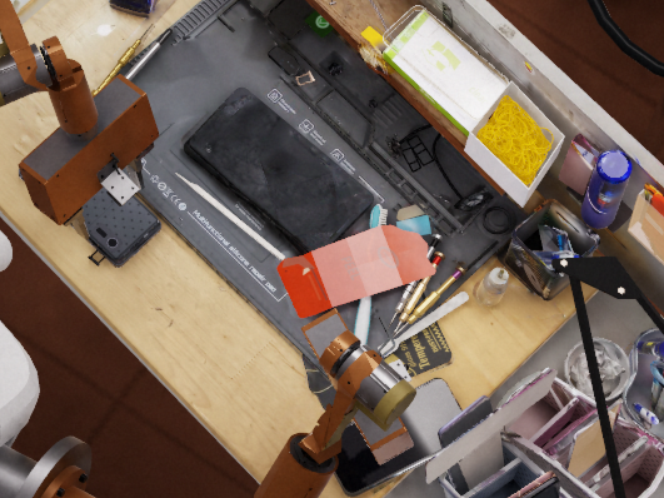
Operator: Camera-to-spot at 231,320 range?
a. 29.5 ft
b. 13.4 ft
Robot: b
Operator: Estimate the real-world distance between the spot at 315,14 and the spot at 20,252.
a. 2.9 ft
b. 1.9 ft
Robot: a
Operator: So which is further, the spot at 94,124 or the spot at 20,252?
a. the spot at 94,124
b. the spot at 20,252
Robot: b
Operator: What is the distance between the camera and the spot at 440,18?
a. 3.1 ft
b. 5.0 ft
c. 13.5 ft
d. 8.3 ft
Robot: c
